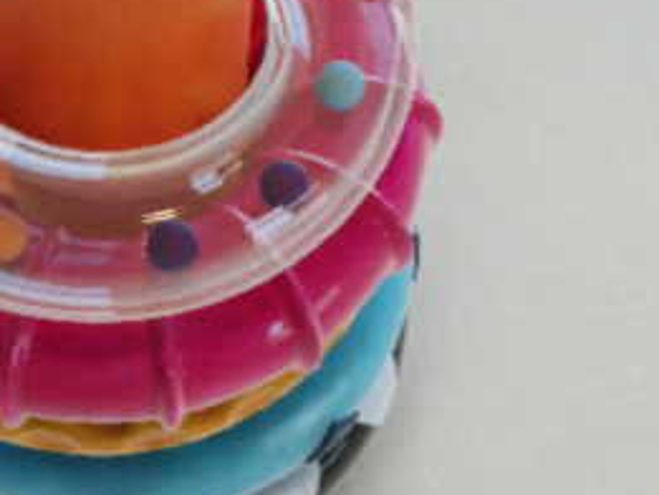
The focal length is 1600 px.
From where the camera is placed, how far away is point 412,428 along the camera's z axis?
314 millimetres

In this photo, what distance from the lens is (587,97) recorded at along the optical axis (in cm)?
35.0

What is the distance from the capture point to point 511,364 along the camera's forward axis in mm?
321

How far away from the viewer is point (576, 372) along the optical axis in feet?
1.06

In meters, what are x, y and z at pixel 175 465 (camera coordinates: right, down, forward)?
(-0.024, 0.034, 0.255)

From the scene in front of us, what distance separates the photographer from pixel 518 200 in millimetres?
337

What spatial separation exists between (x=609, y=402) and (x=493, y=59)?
0.268ft

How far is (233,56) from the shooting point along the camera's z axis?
0.21 meters

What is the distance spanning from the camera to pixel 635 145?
34.6 cm

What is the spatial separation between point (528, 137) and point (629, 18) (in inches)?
1.64

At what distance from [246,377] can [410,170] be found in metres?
0.04

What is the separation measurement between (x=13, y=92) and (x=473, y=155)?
0.15 m

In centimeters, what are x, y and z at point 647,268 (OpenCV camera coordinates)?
(6.7, 0.5, 33.4)

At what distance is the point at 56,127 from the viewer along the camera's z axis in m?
0.21

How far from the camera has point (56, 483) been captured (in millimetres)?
255

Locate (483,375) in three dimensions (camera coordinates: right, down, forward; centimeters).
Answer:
(3.1, 2.5, 32.0)
